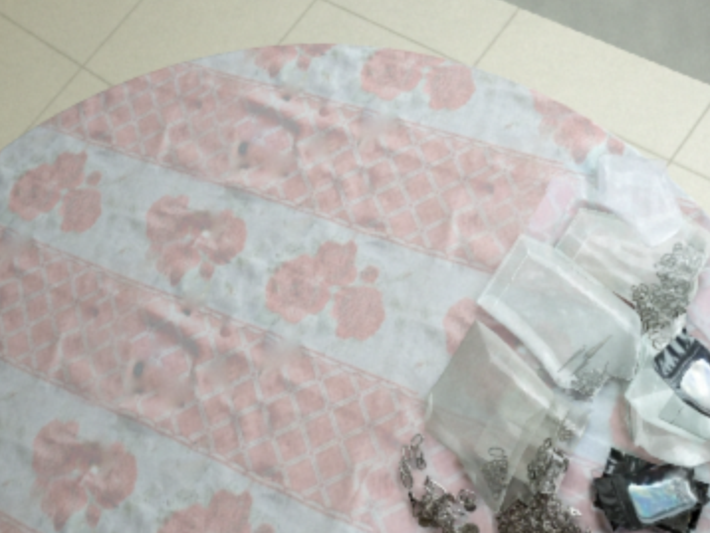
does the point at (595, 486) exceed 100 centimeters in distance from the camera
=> no
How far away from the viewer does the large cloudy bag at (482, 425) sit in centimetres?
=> 68.0 centimeters
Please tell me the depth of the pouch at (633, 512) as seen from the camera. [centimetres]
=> 63.3 centimeters
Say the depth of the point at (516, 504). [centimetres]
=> 66.8 centimeters
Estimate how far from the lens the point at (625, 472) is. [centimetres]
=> 65.3 centimeters
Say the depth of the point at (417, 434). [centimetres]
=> 72.0 centimeters
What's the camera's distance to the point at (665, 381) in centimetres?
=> 66.3 centimeters
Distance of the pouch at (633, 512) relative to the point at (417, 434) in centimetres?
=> 22.2 centimeters
